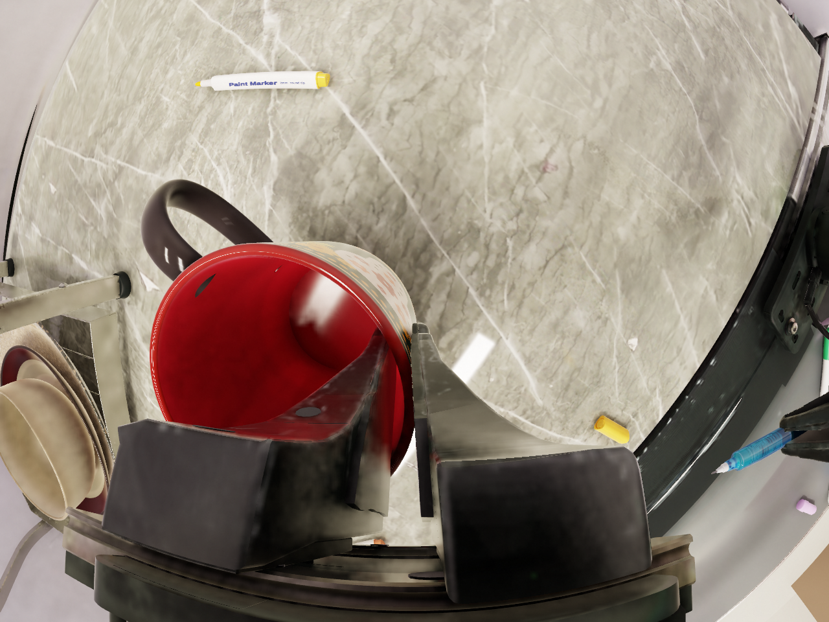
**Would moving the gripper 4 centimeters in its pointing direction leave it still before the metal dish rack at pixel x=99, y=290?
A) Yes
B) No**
A

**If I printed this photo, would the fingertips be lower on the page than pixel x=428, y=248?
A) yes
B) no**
A

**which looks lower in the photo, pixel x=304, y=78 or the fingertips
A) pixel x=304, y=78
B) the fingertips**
B

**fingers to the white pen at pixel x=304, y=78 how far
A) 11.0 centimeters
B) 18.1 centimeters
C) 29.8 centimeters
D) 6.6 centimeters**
B

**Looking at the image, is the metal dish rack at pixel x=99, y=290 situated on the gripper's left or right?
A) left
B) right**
A

